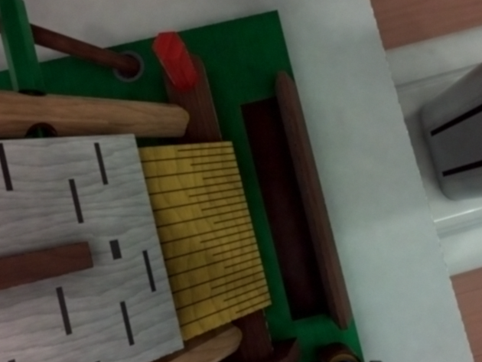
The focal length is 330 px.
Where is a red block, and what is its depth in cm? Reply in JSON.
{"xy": [170, 52], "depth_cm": 15.3}
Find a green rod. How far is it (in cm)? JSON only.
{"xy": [23, 52], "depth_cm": 13.5}
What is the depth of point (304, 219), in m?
0.21
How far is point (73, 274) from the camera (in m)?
0.13
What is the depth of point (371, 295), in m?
0.22
